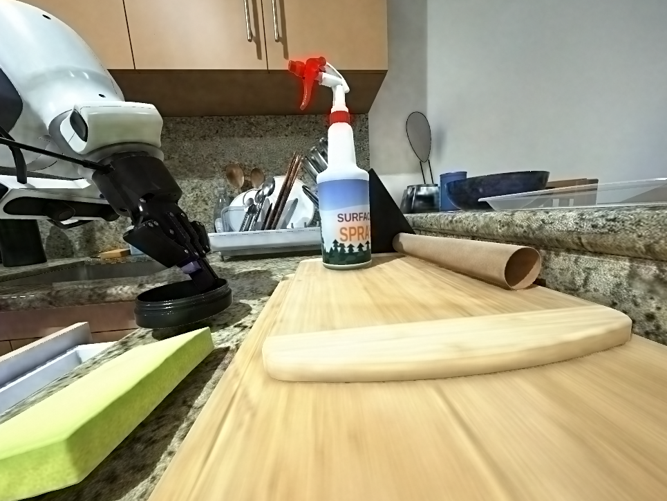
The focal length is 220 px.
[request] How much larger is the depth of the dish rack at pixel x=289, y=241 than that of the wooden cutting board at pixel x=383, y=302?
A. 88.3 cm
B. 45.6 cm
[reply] B
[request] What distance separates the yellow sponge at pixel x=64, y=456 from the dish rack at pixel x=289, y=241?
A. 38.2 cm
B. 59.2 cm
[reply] B
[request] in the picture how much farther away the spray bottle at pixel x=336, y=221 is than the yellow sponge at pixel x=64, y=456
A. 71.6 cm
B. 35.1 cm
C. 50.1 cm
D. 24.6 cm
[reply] D
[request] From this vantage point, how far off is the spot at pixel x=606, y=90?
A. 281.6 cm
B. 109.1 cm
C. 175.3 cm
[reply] B
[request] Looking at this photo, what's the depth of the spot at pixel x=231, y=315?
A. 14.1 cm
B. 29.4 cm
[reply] B
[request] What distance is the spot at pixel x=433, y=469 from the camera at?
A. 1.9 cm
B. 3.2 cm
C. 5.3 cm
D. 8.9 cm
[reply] D
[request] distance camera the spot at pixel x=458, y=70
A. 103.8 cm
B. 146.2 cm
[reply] A
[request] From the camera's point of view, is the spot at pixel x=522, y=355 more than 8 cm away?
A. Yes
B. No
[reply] A
